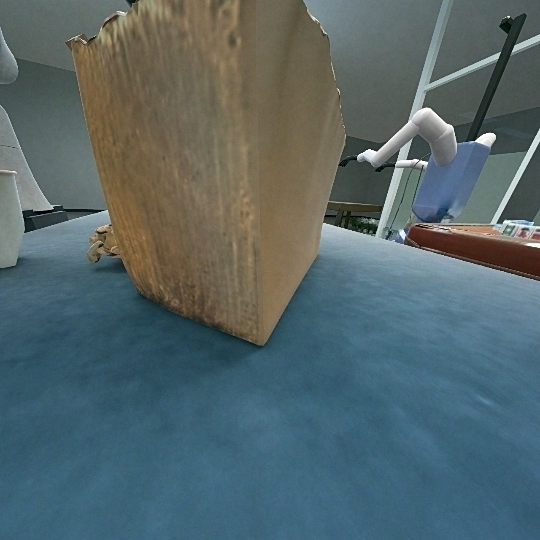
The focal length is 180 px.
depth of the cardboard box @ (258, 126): 2.8 in
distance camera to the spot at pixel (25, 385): 3.3 in
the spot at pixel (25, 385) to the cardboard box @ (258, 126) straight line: 6.0 in
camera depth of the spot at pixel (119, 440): 2.7 in
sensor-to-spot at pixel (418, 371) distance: 4.2 in
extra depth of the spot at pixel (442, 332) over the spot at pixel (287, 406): 2.2 in
